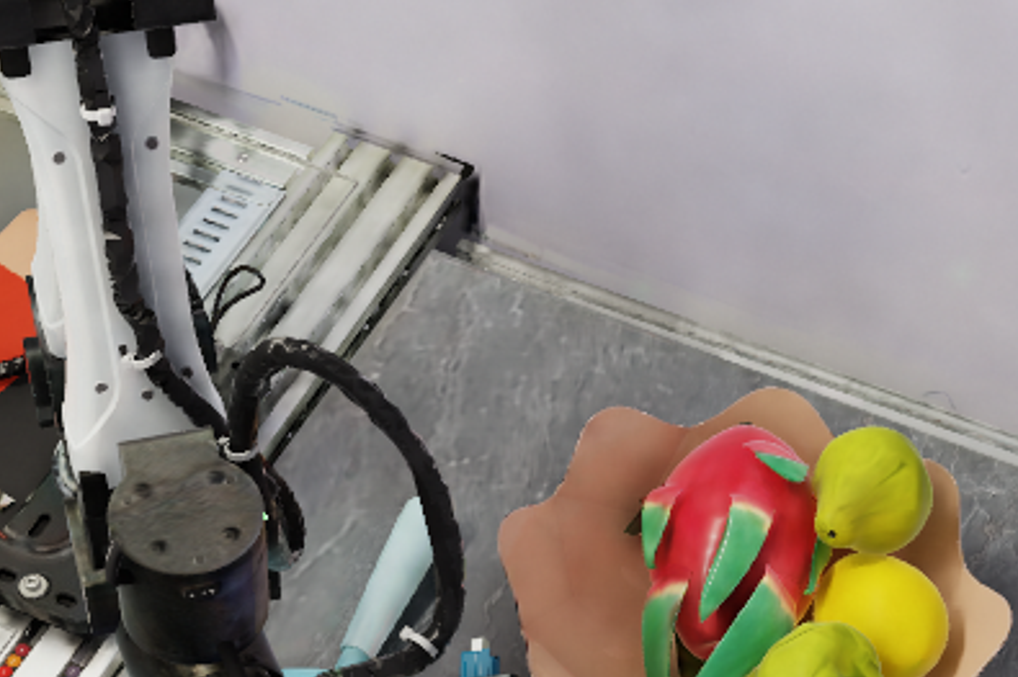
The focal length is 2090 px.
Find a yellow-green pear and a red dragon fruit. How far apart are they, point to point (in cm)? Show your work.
Yellow-green pear: at (862, 469), depth ≈ 103.3 cm
Red dragon fruit: at (758, 513), depth ≈ 101.4 cm
Gap in the image plane ≈ 5.8 cm
Depth gap = 103.3 - 101.4 = 1.9 cm
Total distance = √(gap in the image plane² + depth gap²) = √(5.8² + 1.9²) = 6.1 cm
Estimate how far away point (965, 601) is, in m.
1.051
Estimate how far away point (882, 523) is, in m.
1.027
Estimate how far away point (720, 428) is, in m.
1.110
